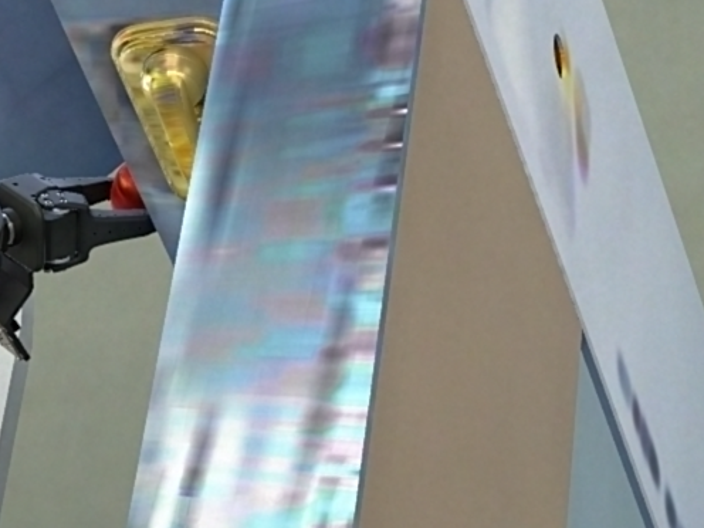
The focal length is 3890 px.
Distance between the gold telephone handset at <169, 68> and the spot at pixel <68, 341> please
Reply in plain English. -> Somewhere around 166 cm.
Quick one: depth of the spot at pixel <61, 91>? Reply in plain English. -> Roughly 253 cm from the viewpoint.
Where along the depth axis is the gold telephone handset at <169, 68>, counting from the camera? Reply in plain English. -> About 226 cm.
